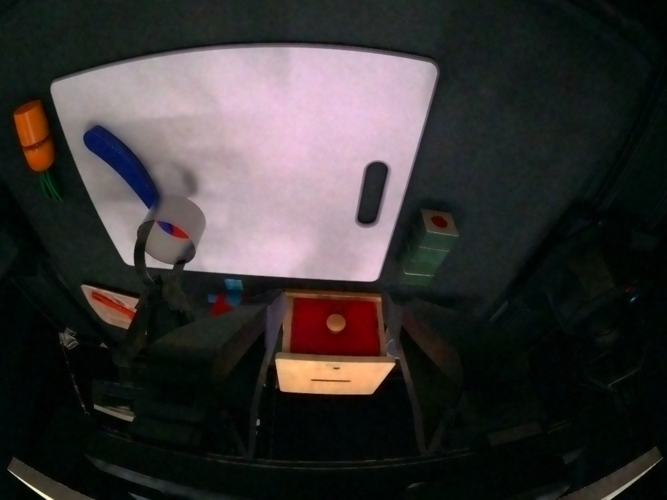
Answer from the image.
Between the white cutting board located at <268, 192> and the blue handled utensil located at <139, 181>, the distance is 13.5 cm.
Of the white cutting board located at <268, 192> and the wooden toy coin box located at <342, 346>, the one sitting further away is the wooden toy coin box.
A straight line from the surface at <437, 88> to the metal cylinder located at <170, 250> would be 27.7 cm long.
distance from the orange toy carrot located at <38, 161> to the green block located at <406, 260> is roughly 43.0 cm
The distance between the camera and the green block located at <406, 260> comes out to 33.3 cm.
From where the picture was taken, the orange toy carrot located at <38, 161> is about 20.8 cm away.
